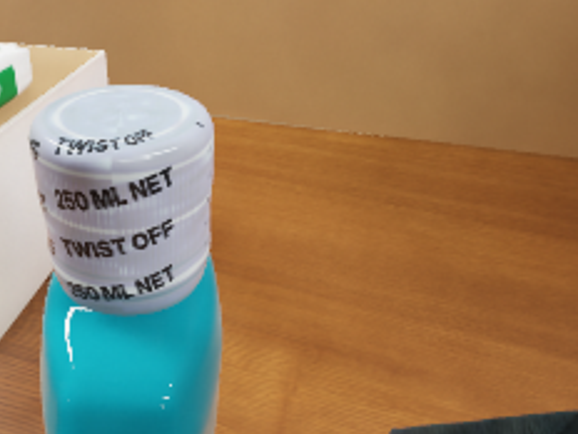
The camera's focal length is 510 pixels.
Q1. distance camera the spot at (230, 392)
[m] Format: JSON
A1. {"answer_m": 0.243}

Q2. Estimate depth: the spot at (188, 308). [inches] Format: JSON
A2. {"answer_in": 3.7}

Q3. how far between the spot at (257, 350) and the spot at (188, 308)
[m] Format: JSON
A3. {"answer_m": 0.180}

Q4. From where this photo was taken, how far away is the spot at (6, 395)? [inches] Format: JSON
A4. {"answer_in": 8.6}

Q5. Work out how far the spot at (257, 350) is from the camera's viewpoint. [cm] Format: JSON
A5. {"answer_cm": 26.7}

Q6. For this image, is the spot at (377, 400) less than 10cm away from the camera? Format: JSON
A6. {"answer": false}

